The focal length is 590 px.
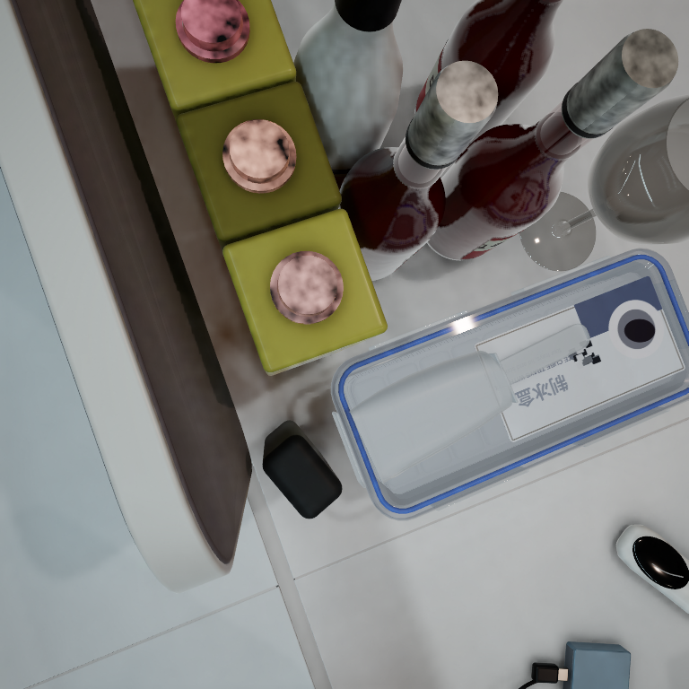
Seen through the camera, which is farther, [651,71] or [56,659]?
[56,659]

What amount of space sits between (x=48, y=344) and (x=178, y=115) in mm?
297

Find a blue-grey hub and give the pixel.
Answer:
(584,656)

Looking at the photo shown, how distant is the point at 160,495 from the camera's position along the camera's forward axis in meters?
0.186

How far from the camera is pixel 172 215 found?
1.766 ft

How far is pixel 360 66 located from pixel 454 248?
0.221 meters

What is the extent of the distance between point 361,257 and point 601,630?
0.469 m

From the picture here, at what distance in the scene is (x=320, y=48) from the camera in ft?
1.127

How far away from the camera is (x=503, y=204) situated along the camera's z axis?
0.419 metres

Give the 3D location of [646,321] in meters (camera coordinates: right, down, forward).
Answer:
(0.244, -0.019, 0.478)

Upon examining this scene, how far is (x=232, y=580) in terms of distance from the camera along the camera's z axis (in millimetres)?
526

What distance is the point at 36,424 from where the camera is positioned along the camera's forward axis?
0.513 meters

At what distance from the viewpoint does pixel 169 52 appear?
30.8cm

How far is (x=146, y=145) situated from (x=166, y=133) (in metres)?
0.021

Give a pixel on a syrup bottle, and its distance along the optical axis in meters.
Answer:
(387, 191), 0.378 meters

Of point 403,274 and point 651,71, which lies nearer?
point 651,71

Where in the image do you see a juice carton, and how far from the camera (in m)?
(309,263), 0.298 m

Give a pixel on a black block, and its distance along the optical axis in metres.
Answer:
(304,488), 0.382 metres

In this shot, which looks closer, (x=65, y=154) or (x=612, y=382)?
(x=65, y=154)

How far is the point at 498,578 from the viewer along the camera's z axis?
0.555 meters

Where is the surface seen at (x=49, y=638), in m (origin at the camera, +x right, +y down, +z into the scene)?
(-0.252, 0.251, 0.504)
